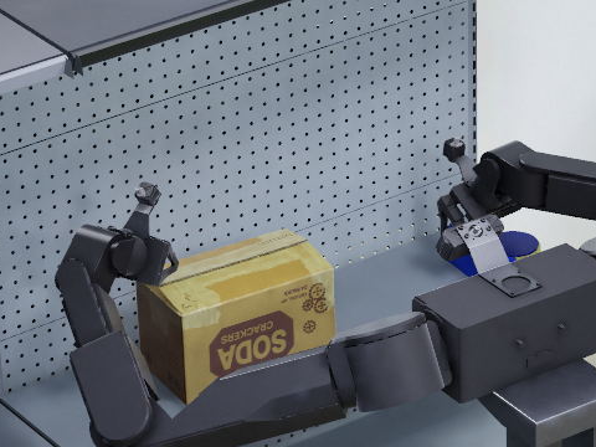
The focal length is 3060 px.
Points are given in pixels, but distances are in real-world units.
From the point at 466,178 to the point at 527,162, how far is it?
0.515 feet

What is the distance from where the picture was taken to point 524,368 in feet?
13.568

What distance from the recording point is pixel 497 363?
410.3cm

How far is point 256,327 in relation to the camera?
177.33 inches

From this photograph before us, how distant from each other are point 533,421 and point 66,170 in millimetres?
892

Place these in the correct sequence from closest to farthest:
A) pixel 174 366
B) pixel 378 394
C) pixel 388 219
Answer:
pixel 378 394, pixel 174 366, pixel 388 219

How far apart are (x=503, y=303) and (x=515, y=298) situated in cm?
2.1

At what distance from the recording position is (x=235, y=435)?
13.408ft

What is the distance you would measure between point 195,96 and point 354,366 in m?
0.748

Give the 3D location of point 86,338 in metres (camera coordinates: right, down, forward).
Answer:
(-0.290, 0.157, 4.194)

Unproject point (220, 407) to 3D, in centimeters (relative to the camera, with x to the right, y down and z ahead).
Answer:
(-10.3, 24.5, 407.7)

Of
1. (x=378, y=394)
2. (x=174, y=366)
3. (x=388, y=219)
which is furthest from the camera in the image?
(x=388, y=219)

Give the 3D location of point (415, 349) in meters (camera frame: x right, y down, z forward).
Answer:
(0.154, 0.166, 4.031)

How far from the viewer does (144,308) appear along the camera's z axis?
4539 millimetres

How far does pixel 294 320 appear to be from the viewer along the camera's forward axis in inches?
178.63

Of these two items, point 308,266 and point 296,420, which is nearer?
point 296,420

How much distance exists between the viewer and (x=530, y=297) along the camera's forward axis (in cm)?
411.0

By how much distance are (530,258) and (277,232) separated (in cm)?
55.2

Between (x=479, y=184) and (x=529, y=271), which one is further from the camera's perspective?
(x=479, y=184)

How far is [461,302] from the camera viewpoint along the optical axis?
4.104m

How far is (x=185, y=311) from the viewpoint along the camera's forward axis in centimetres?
443.2

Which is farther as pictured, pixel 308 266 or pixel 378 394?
pixel 308 266

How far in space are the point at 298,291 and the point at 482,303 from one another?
485mm
